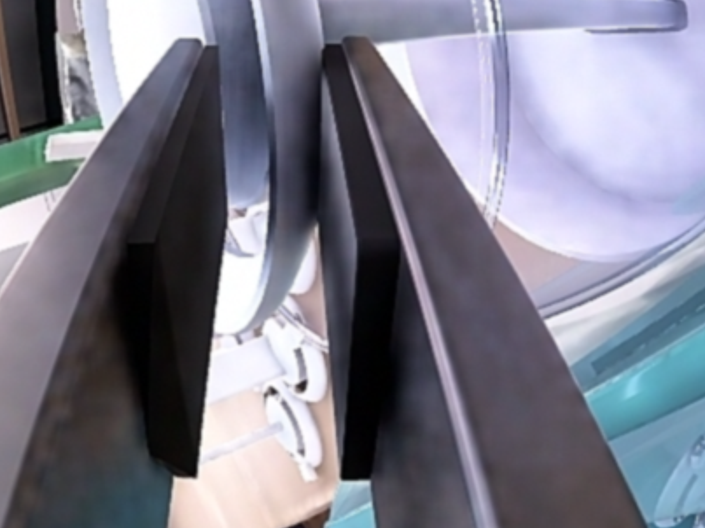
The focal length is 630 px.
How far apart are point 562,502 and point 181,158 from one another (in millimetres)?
42

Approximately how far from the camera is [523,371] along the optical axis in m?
0.032

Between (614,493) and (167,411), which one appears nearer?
(614,493)

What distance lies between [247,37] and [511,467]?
8.5 centimetres

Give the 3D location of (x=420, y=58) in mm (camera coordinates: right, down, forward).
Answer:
(28, -83, 243)

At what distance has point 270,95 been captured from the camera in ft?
0.246

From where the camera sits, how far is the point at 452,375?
0.105ft

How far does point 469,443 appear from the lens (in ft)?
0.093

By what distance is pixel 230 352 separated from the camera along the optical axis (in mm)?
592

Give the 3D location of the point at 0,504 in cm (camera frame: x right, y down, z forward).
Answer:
(-1.5, 1.1, 2.3)

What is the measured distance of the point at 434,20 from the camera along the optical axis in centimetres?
12.9

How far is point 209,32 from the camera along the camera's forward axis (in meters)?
0.092

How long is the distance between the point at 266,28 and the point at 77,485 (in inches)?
2.27

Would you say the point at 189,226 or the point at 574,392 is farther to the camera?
the point at 189,226

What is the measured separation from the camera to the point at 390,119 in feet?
0.194

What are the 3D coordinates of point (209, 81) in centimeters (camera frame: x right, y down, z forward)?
(-1.7, -2.2, 7.2)

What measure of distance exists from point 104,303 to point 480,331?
23mm

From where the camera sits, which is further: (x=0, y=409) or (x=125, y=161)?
(x=125, y=161)

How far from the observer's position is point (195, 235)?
0.062 meters

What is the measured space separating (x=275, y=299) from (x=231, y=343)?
25.72 inches
